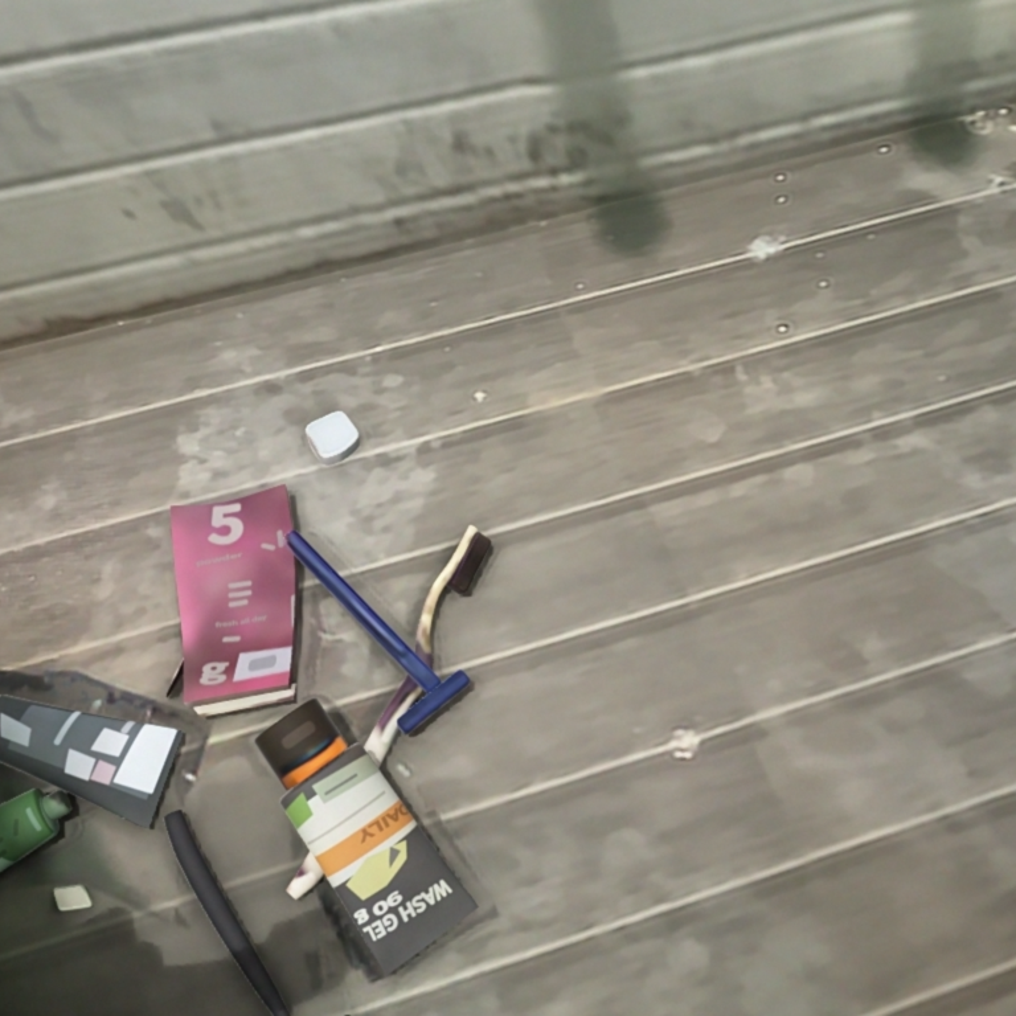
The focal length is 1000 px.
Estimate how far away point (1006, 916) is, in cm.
43.3
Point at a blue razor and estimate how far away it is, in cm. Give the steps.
Location: (423, 708)
Opposite edges: (295, 530), (439, 709)
Size in the image = sqrt((439 - 295)^2 + (709 - 530)^2) = 230 px
True size: about 11.3 cm
Distance = focal length * true size / size in the image = 1000 * 11.3 / 230 = 49.1 cm
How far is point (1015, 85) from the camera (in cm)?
63.5
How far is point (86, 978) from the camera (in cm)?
42.3
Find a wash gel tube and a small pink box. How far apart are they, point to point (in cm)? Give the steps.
Wash gel tube: pixel (373, 836), depth: about 41.8 cm
Small pink box: pixel (236, 659), depth: about 47.3 cm
Gap in the image plane: about 9.6 cm
Depth gap = 47.3 - 41.8 = 5.5 cm
Distance = sqrt(gap in the image plane^2 + depth gap^2) = sqrt(9.6^2 + 5.5^2) = 11.1 cm
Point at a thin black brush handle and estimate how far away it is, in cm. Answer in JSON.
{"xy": [183, 852], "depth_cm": 43.7}
